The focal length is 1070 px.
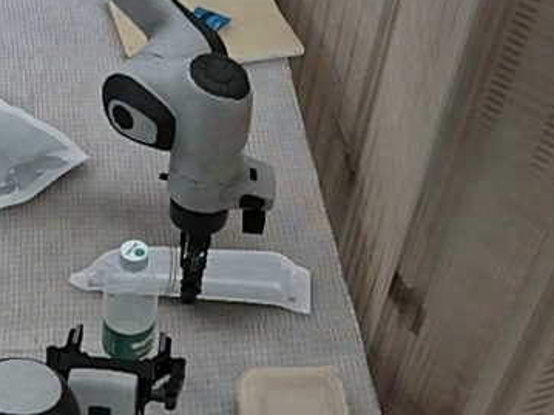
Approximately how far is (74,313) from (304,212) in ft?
1.22

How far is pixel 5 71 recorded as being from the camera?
167.0 cm

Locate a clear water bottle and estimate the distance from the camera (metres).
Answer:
(121,304), 1.163 metres

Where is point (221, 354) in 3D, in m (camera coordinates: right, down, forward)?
(-0.070, 0.184, 1.333)

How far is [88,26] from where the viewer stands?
5.840ft

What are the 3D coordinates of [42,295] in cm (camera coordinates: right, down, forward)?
(-30.3, 11.3, 136.2)

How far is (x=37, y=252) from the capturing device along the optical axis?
1.41 meters

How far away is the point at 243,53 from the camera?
175.7 cm

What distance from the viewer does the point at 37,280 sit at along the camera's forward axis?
1.38 m

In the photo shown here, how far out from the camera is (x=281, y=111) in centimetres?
168.4

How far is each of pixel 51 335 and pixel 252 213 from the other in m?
0.30

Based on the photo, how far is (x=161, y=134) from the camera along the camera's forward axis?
3.956 feet

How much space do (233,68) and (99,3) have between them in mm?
716

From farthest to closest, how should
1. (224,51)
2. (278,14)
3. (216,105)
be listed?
(278,14) → (224,51) → (216,105)

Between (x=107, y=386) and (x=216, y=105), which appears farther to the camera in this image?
(x=216, y=105)

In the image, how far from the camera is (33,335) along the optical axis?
4.313 feet

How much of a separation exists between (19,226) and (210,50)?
0.38 meters
